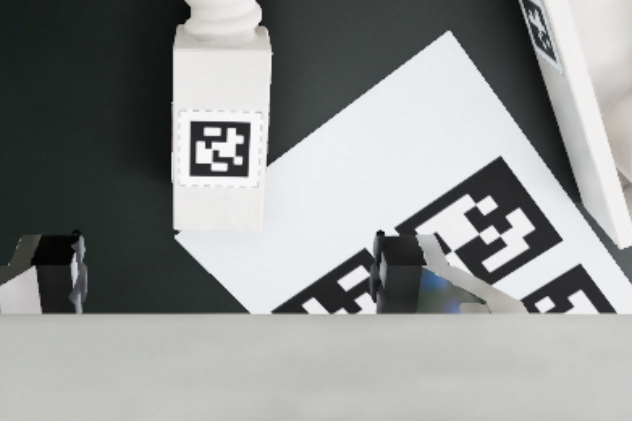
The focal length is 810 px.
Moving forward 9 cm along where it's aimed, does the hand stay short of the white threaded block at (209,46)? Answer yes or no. No.
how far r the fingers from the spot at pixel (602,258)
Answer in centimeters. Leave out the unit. 18.2
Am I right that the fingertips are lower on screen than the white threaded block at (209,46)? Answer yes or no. Yes.
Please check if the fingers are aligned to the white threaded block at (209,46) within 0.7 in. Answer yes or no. No.
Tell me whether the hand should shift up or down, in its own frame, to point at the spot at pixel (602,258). down
